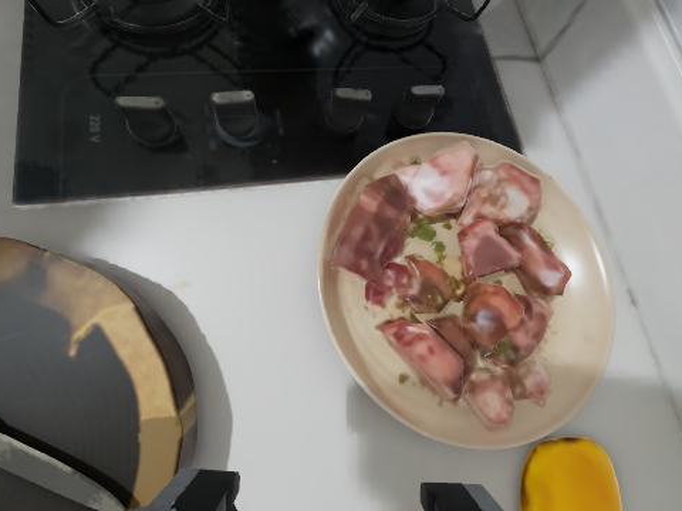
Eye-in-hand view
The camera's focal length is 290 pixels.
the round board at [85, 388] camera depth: 170 millimeters
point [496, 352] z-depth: 233 millimeters
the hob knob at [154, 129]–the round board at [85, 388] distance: 199 millimeters
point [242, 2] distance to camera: 296 millimeters
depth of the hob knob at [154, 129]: 231 millimeters
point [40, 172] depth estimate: 219 millimeters
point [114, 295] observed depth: 184 millimeters
